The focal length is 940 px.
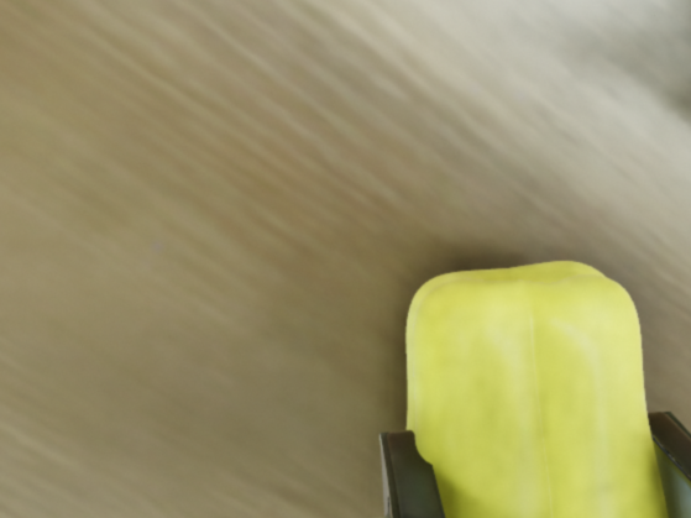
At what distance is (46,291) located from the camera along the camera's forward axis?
177 millimetres

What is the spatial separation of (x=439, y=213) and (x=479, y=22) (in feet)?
0.118

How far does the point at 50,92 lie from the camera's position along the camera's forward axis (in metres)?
0.170

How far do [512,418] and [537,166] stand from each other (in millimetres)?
57

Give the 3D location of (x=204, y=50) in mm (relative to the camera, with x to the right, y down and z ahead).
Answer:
(-25, -38, 171)

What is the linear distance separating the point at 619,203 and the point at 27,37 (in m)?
0.114

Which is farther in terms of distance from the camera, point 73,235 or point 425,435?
point 73,235

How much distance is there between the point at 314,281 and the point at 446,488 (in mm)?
52

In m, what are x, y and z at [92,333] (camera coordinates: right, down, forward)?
(-0.048, 0.014, 0.179)

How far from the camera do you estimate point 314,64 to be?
0.566 ft

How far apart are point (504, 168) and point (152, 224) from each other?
67mm

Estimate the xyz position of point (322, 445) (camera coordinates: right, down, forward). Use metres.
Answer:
(-0.005, 0.037, 0.187)

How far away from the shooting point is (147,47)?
6.69 inches

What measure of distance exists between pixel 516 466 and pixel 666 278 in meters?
0.064

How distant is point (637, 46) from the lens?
0.176m

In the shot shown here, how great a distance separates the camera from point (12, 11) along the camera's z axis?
0.167 meters

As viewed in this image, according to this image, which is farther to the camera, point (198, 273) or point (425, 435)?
point (198, 273)

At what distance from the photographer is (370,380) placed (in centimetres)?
18.5

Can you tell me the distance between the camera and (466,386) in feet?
0.467

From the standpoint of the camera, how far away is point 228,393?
184 millimetres
